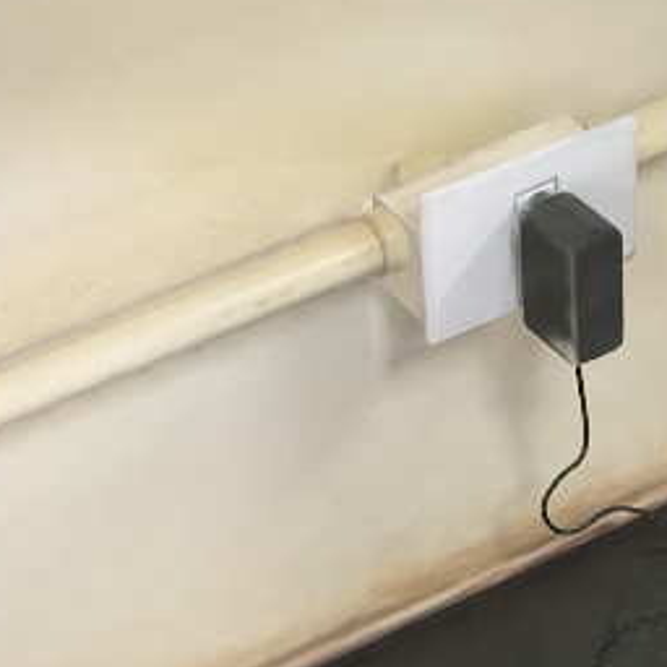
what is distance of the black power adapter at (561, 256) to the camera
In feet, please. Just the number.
4.9
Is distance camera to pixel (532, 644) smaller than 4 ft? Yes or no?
No
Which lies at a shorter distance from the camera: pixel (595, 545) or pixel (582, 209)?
pixel (582, 209)
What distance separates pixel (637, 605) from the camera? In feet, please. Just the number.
5.6
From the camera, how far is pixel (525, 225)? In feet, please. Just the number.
5.0
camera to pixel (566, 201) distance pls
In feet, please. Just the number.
5.0
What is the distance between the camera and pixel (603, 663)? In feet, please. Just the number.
5.5
